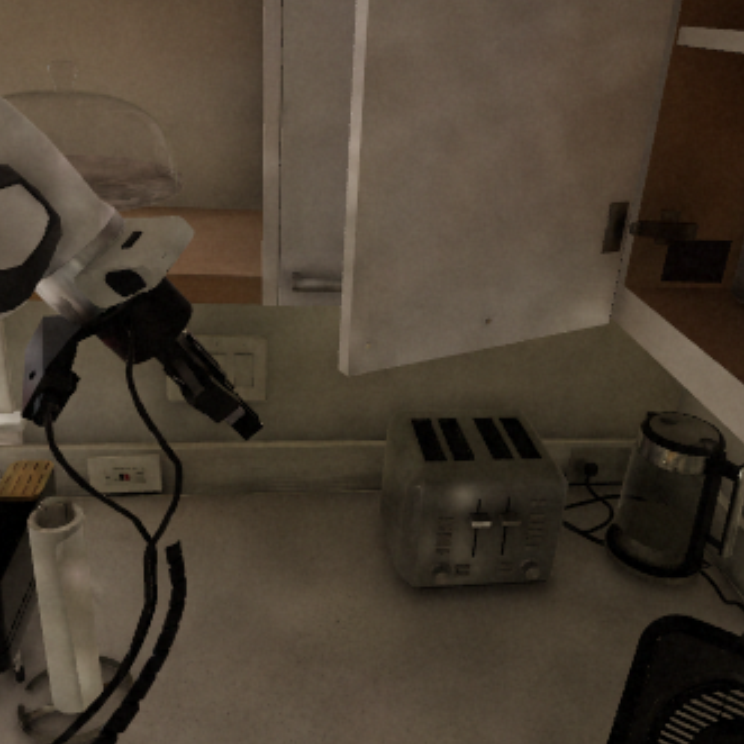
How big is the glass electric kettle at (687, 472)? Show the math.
Real size: about 26.0 cm
Edges: (665, 570), (700, 418)
Size in pixels = sqrt((700 - 665)^2 + (570 - 418)^2) = 156 px
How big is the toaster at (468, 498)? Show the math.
Real size: about 32.6 cm
Edges: (379, 498), (566, 498)
Size in pixels = 566 - 379 = 187 px
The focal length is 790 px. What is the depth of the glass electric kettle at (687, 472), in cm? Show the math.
Distance = focal length * real size / size in pixels = 790 * 26.0 / 156 = 131.7 cm
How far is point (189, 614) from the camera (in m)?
1.173
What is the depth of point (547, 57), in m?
0.791
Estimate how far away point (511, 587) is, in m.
1.281
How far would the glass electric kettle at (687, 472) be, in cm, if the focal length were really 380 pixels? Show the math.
Distance = focal length * real size / size in pixels = 380 * 26.0 / 156 = 63.3 cm
